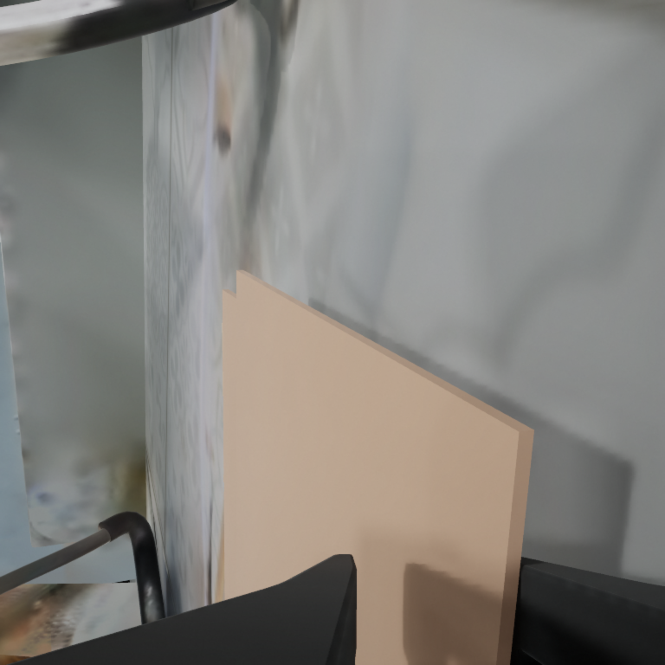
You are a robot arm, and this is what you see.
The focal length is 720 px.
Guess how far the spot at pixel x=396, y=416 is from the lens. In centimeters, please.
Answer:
Approx. 11 cm.
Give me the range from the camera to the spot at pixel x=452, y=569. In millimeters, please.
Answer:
Approx. 95 mm.
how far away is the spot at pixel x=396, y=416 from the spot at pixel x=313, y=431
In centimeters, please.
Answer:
Approx. 4 cm.
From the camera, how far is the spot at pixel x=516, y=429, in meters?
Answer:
Approx. 0.08 m.
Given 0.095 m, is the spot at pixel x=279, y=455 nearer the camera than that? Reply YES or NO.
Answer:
NO.
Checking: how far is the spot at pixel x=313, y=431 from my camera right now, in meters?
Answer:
Approx. 0.15 m.
